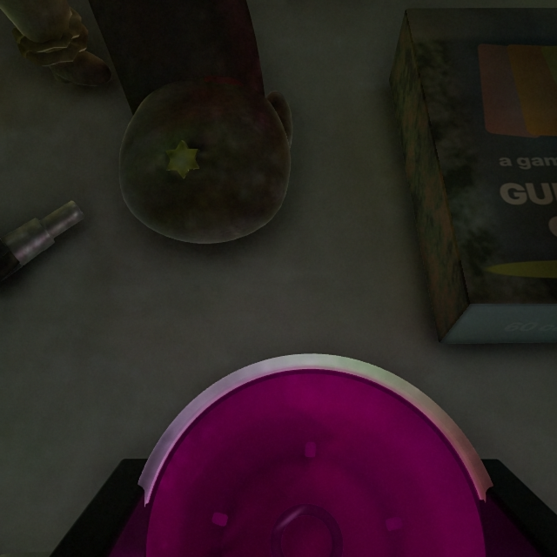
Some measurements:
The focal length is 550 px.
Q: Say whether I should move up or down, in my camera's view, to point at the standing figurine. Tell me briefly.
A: In the picture, up.
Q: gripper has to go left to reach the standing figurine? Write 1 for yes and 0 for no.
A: 1
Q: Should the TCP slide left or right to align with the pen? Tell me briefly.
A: Hmm, left.
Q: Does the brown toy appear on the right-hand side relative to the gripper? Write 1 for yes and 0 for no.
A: 0
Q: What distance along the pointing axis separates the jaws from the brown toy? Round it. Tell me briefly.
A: Roughly 3cm.
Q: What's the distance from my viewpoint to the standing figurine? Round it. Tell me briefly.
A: The camera is 16cm from the standing figurine.
